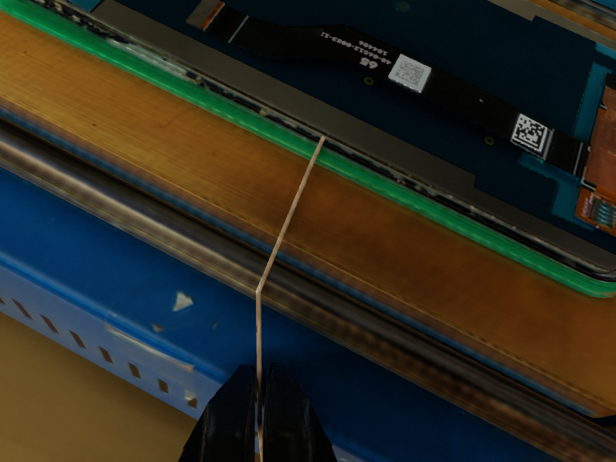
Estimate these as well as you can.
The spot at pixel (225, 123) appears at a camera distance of 13 centimeters.
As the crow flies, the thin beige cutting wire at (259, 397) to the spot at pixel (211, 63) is 7 centimeters.
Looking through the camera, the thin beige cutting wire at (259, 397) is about 12 centimeters away.
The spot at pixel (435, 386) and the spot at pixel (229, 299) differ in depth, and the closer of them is the spot at pixel (435, 386).
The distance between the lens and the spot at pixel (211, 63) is 13 centimeters.
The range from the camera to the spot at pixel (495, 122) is 13 centimeters.
